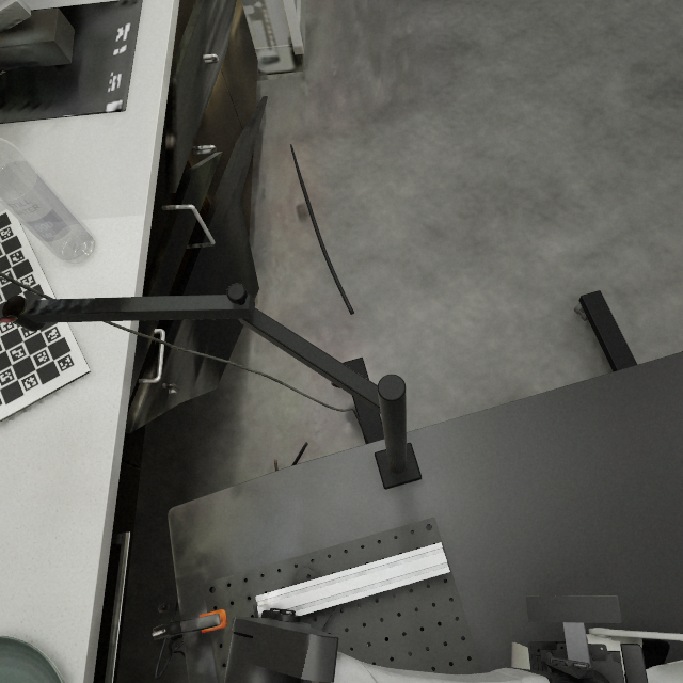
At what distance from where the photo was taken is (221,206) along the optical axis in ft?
5.190

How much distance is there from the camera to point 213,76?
5.149ft

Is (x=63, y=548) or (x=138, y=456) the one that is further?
(x=138, y=456)

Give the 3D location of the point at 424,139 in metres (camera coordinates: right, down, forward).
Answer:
(0.296, -0.723, 2.154)

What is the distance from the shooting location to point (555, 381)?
69.14 inches

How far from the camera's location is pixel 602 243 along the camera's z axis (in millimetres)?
1916

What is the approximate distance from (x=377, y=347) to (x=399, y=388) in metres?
1.276

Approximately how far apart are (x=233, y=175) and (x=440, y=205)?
0.716m

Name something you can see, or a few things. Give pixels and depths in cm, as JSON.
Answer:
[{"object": "clear bottle", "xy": [37, 213], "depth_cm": 90.5}]

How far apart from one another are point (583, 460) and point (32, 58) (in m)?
1.191

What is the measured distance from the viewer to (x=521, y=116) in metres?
2.148

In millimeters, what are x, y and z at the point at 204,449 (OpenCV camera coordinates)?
(-407, 321, 1788)

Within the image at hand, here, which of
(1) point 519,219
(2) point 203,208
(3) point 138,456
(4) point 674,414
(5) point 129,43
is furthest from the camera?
(1) point 519,219

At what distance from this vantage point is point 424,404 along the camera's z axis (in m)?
1.770

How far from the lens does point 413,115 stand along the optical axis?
2.202 metres

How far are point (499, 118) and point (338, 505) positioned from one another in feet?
5.631

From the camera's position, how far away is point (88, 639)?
2.631ft

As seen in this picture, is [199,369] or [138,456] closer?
[138,456]
